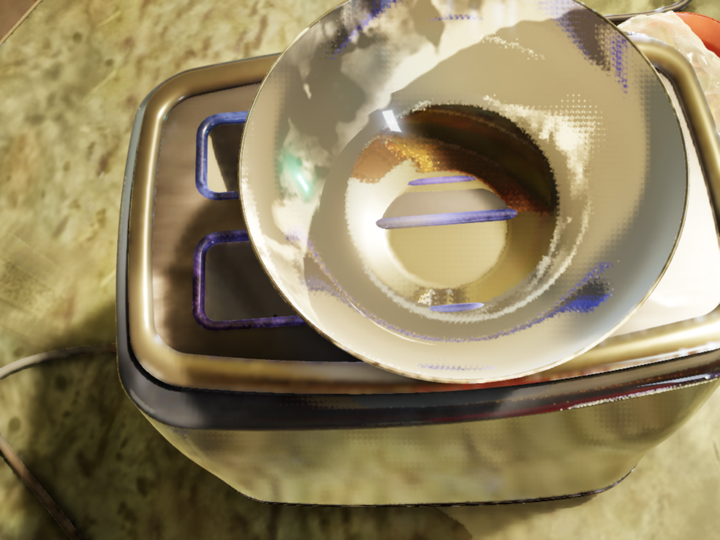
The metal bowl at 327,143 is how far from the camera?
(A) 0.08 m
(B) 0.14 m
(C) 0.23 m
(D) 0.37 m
C
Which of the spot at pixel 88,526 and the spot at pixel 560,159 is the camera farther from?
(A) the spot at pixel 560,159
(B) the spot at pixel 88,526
B
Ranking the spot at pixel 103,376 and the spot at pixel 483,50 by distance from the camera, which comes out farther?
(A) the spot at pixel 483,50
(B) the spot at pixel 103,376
B
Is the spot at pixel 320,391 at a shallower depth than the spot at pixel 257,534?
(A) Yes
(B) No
A
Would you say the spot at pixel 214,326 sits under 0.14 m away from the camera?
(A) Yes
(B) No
B
